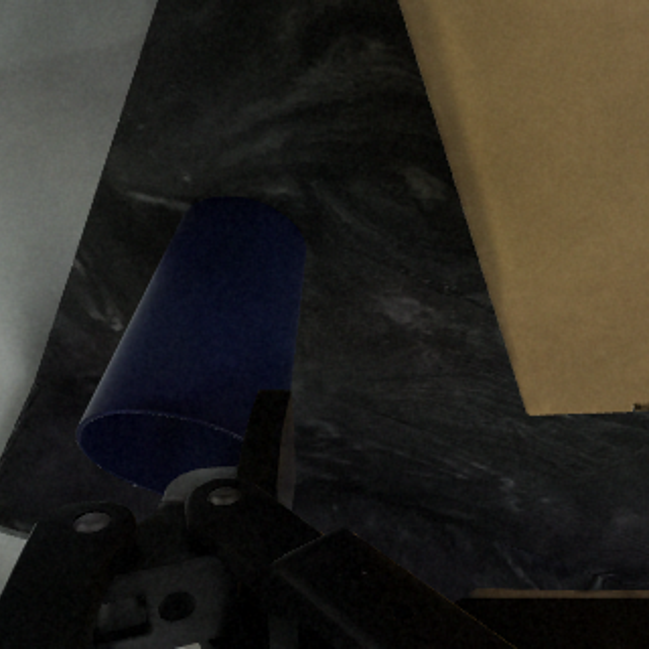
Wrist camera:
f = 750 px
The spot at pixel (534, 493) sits 41 centimetres from the gripper's fingertips.
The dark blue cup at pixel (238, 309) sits 15 centimetres from the gripper's fingertips.
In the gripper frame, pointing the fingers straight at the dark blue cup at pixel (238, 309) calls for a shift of 8 centimetres left and 2 centimetres down.
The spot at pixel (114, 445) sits 20 centimetres from the gripper's fingertips.
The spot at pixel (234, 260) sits 17 centimetres from the gripper's fingertips.
